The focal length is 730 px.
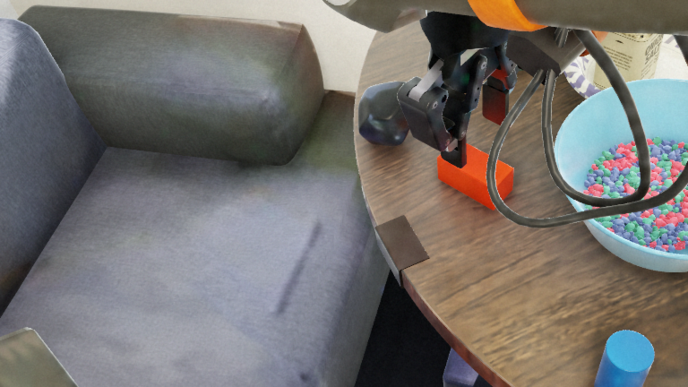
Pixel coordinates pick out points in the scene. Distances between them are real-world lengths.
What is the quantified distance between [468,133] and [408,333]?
110.0 cm

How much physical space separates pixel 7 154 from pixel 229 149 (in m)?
0.432

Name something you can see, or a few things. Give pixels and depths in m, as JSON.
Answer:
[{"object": "blue cylinder block", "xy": [623, 352], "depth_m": 0.464}]

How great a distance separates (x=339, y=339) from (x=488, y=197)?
2.687 feet

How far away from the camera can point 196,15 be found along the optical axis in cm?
162.5

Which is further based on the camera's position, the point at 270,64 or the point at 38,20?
the point at 38,20

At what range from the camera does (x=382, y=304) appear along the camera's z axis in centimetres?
176.8

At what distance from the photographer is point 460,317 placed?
56.2 centimetres

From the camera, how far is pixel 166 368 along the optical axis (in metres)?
1.303

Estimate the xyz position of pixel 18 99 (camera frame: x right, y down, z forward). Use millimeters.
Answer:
(-636, -183, 1431)

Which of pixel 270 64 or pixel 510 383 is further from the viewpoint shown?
pixel 270 64

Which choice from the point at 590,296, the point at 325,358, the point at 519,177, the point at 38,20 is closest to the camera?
the point at 590,296

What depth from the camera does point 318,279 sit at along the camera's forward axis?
1.384 metres

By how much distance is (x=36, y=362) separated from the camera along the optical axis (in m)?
0.362

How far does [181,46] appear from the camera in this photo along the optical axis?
61.35 inches

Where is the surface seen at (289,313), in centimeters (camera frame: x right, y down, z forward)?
(-9.9, 21.9, 134.4)

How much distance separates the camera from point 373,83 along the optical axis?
2.416ft

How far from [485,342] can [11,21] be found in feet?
4.196
